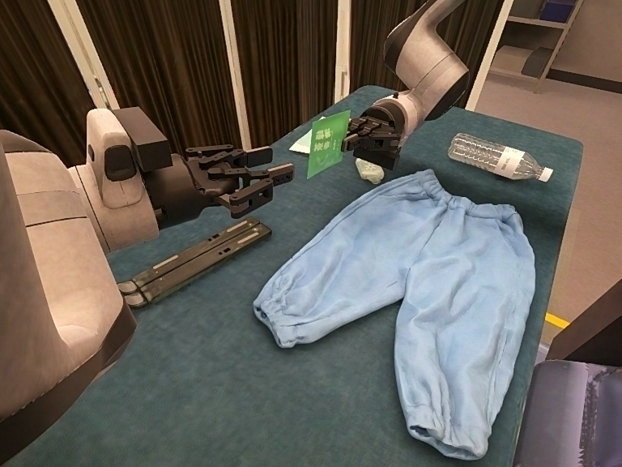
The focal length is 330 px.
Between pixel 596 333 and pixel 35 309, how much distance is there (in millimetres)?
849

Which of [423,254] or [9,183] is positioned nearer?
[9,183]

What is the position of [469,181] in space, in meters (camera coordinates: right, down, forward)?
(0.377, -0.124, 0.776)

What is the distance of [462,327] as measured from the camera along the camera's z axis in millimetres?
493

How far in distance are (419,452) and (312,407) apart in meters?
0.139

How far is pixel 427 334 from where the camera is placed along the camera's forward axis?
1.491 feet

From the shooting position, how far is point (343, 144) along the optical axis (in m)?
0.504

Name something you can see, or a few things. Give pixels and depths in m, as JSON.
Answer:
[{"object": "folded stand", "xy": [250, 229], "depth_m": 0.631}, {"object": "green packet", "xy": [329, 137], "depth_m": 0.465}, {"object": "clear plastic bottle", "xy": [516, 163], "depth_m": 0.739}, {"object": "light blue sweatpants", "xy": [410, 247], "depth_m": 0.598}]

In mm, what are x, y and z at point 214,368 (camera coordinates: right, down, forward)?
(-137, 190, 460)

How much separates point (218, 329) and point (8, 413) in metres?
0.446

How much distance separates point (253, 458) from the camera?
38.6 cm

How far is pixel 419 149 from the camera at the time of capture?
2.865ft

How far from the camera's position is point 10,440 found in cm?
7.6

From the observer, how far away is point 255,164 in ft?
1.433

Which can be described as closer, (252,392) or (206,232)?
(252,392)

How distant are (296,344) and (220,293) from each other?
0.157 metres

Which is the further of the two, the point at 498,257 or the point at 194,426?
the point at 498,257

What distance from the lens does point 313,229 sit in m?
0.657
